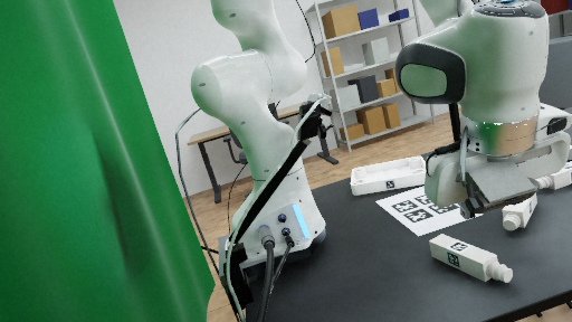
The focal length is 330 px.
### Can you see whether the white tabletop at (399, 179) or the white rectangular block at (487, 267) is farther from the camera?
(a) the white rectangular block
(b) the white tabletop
b

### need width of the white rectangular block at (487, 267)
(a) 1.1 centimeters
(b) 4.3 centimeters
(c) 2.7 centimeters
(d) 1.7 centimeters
b

